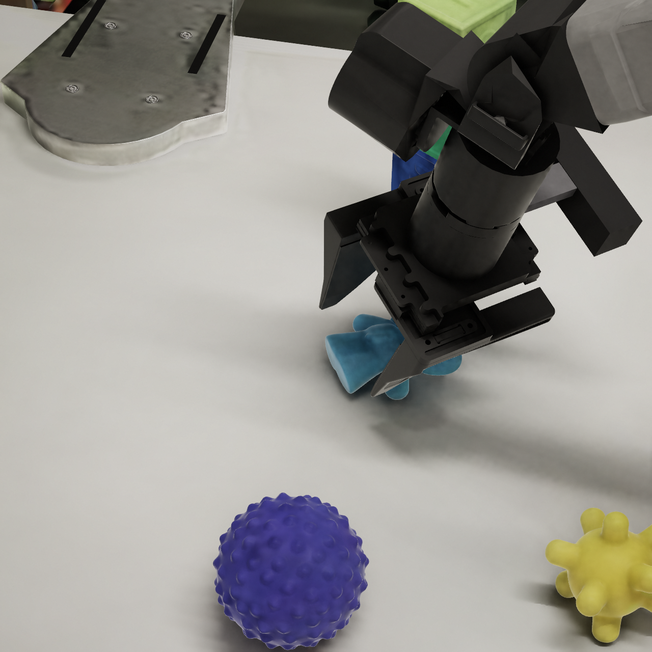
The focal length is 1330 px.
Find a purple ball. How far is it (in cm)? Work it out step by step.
Pixel: (295, 583)
Edges: (237, 514), (344, 627)
Size in the image = √((344 − 237)² + (627 − 514)²) = 156 px
Actual size ≈ 8.4 cm
Depth = focal length × actual size / size in the image = 1330 × 8.4 / 156 = 71.6 cm
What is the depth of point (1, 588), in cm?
77.8
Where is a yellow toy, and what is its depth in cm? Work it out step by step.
Pixel: (610, 566)
Edges: (582, 531), (646, 609)
Size in the image = √((646 − 582)² + (609 − 531)²) = 101 px
Actual size ≈ 5.6 cm
Depth = focal length × actual size / size in the image = 1330 × 5.6 / 101 = 73.7 cm
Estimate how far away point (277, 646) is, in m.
0.730
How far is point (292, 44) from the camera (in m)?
1.187
